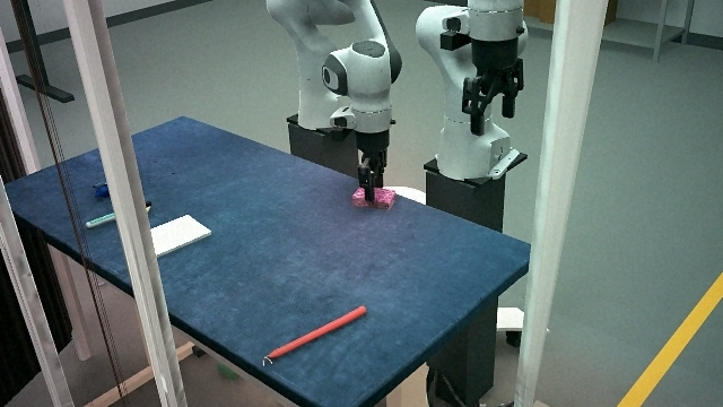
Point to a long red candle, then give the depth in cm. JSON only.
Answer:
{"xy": [341, 320], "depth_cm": 127.4}

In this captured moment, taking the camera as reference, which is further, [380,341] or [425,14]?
[425,14]

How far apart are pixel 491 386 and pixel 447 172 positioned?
0.743 m

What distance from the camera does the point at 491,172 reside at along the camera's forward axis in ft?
5.708

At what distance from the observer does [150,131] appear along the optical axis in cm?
208.3

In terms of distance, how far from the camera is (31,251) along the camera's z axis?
79.26 inches

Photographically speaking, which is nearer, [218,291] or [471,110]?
[471,110]

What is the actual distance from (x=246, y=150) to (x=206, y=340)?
76.0 cm

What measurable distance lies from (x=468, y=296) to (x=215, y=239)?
1.834 ft

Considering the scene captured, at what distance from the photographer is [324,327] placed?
4.133 ft

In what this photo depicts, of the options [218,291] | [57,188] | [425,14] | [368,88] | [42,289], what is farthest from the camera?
[42,289]

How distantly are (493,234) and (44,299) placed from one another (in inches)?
52.19

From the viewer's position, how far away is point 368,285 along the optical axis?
4.534ft

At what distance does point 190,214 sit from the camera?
1653mm

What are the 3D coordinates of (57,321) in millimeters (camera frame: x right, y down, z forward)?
(-895, 347, 2147)

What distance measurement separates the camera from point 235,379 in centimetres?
221.5

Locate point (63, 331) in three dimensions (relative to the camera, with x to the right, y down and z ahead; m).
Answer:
(-0.889, 0.383, 2.181)

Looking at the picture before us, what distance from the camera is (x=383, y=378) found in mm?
1160
